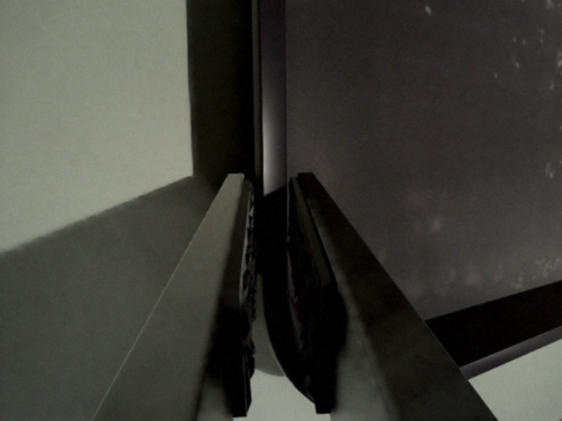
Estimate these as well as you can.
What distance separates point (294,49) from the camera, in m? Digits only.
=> 0.104
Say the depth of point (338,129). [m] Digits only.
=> 0.114
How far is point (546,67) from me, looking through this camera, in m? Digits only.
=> 0.164
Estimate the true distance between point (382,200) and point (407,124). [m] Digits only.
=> 0.030
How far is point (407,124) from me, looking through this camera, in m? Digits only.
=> 0.127
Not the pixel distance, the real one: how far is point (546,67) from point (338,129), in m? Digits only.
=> 0.124
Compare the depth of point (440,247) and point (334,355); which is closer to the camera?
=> point (334,355)
